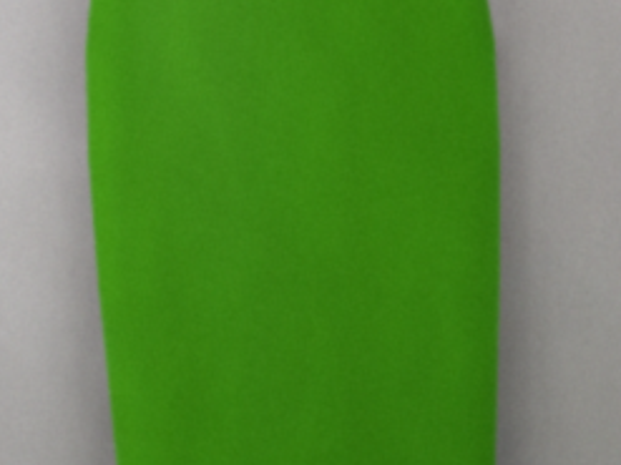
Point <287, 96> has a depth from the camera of seven centimetres.
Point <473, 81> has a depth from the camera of eight centimetres.
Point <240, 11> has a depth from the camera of seven centimetres.
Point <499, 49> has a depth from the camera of ten centimetres.
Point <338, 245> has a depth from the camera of seven centimetres.
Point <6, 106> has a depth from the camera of ten centimetres.
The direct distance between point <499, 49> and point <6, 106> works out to four centimetres.
